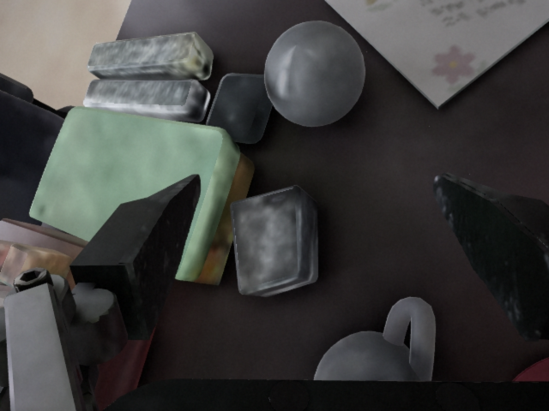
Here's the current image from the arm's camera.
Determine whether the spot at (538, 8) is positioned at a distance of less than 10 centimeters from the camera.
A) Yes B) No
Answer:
B
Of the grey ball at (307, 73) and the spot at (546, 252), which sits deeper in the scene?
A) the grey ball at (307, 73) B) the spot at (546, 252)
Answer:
A
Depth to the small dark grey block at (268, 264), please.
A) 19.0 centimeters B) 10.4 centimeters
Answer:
A
